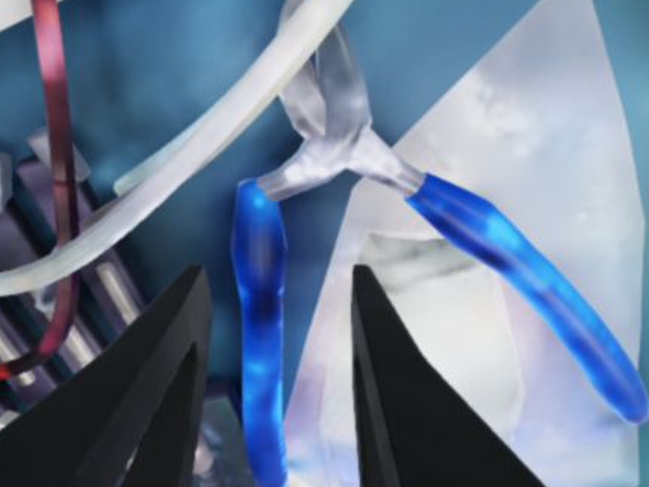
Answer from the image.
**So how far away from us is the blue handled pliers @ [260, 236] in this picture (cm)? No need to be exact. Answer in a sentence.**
Relative to the camera, the blue handled pliers @ [260, 236] sits at a depth of 11 cm.

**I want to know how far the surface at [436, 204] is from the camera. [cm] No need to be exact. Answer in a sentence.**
In camera coordinates, the surface at [436, 204] has a depth of 11 cm.

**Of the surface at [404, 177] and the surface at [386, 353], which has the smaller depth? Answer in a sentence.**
Weighing the surface at [404, 177] against the surface at [386, 353] for camera distance, the nearer is the surface at [386, 353].

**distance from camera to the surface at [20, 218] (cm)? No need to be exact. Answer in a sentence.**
Relative to the camera, the surface at [20, 218] sits at a depth of 12 cm.

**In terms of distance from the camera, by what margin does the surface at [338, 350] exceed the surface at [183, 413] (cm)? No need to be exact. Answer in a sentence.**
The front-to-back separation from the surface at [183, 413] back to the surface at [338, 350] is 4 cm.

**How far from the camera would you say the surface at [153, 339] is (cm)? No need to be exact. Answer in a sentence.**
In camera coordinates, the surface at [153, 339] has a depth of 8 cm.

